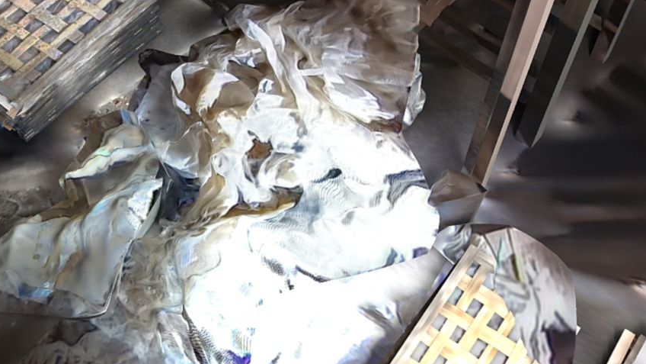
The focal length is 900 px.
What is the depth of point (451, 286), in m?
2.194
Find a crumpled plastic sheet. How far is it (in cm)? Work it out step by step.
Pixel: (62, 265)
Edge pixels: (38, 286), (104, 115)
Size in pixels = √((104 - 38)² + (286 - 115)²) = 183 px
Real size ≈ 51.3 cm
Depth = focal length × real size / size in pixels = 900 × 51.3 / 183 = 252.3 cm
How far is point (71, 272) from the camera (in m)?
2.279
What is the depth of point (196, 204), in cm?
238.0
